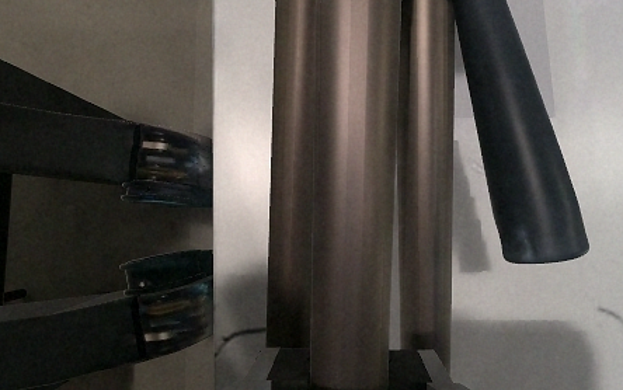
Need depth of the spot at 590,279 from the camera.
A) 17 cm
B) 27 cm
A
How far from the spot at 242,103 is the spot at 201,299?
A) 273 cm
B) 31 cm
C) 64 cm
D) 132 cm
B
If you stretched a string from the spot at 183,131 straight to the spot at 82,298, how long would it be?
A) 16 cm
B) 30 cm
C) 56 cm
B
